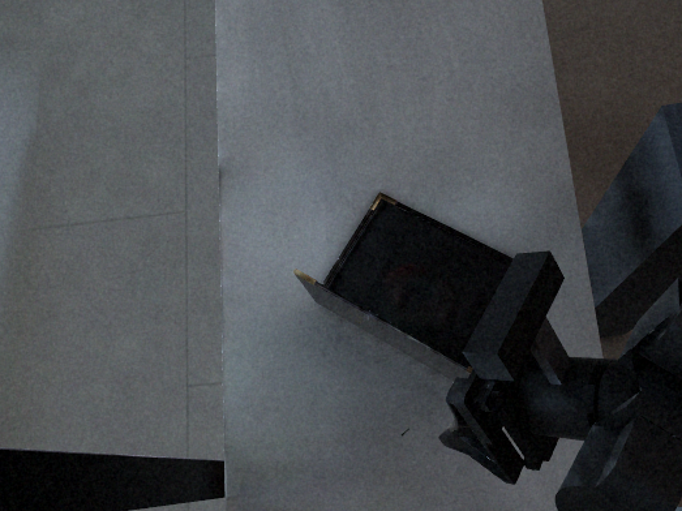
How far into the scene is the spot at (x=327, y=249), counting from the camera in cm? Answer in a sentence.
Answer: In camera coordinates, the spot at (x=327, y=249) has a depth of 86.0cm.
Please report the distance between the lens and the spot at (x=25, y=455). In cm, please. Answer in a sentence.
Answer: The spot at (x=25, y=455) has a depth from the camera of 41.6cm.
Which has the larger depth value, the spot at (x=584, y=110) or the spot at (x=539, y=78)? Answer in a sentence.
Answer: Comparing how far the spot at (x=584, y=110) and the spot at (x=539, y=78) are from the camera, the farther is the spot at (x=584, y=110).
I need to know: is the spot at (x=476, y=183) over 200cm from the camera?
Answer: no
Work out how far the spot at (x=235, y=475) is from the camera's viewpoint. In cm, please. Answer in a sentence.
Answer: The image puts the spot at (x=235, y=475) at a depth of 78.5cm.
